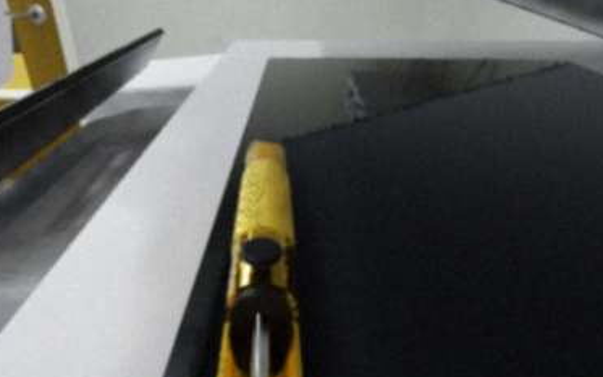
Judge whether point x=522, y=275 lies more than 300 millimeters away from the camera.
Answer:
no
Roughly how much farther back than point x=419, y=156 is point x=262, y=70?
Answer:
167 millimeters
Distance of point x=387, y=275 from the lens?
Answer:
140 millimeters
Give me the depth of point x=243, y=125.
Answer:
263 millimeters
